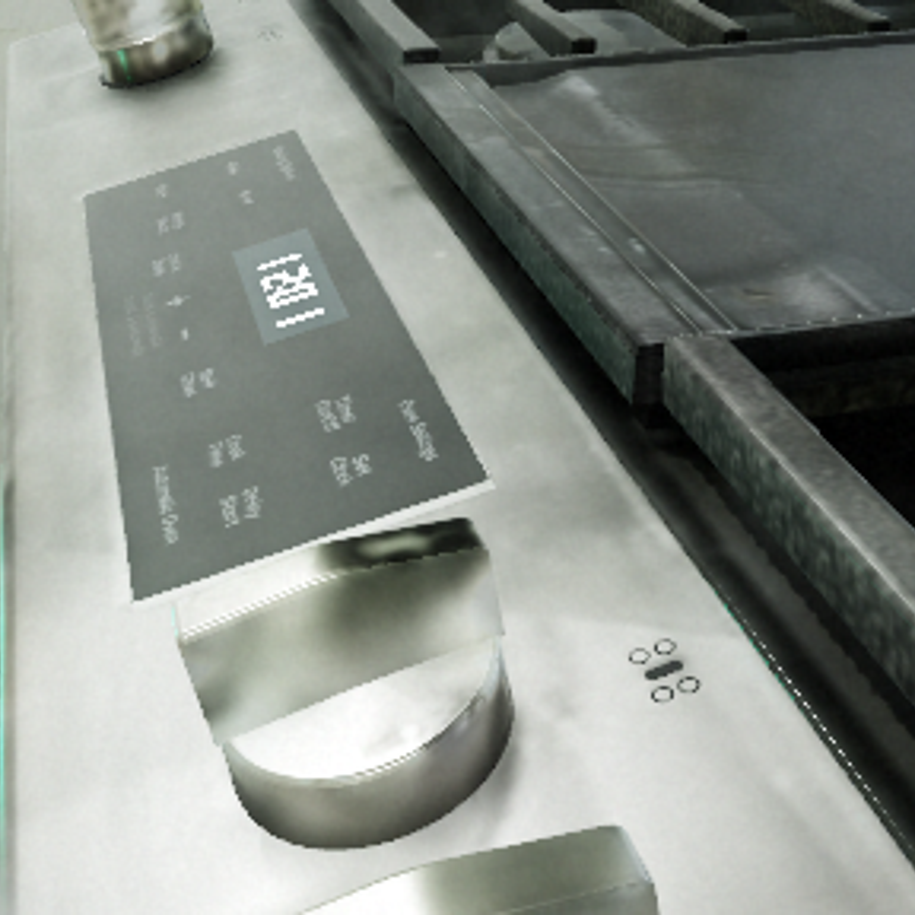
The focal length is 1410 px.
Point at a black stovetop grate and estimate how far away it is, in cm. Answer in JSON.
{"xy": [881, 595], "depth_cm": 22.4}
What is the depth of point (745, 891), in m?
0.202
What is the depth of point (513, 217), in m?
0.380
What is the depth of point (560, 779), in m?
0.227
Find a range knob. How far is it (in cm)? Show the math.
Location: (344, 729)
Edge pixels: (312, 546), (419, 829)
Span in pixels = sqrt((419 - 312)^2 + (829 - 546)^2) = 303 px
Real span: about 4.8 cm
Depth = focal length * real span / span in pixels = 1410 * 4.8 / 303 = 22.3 cm
